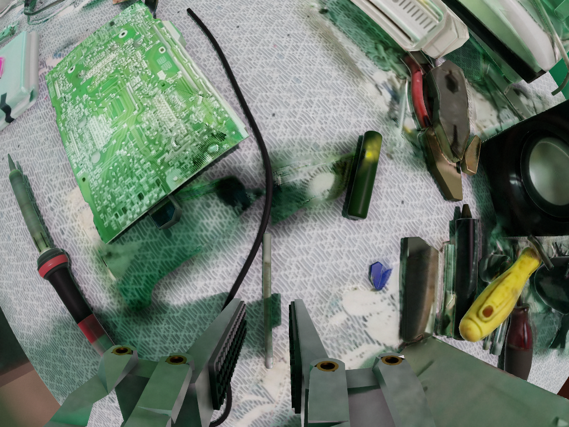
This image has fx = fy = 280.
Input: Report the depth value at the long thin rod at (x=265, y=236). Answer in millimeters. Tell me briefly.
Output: The range from the camera to the long thin rod at (x=265, y=236) is 181 mm.
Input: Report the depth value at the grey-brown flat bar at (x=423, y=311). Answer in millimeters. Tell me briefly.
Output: The range from the camera to the grey-brown flat bar at (x=423, y=311) is 181 mm.
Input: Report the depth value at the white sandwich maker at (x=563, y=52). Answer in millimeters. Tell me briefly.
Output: The range from the camera to the white sandwich maker at (x=563, y=52) is 121 mm.
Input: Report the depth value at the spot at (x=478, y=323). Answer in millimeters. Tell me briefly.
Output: The range from the camera to the spot at (x=478, y=323) is 150 mm.
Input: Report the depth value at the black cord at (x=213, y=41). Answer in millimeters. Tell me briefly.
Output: The range from the camera to the black cord at (x=213, y=41) is 194 mm.
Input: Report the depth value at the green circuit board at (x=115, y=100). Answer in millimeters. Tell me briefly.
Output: The range from the camera to the green circuit board at (x=115, y=100) is 171 mm.
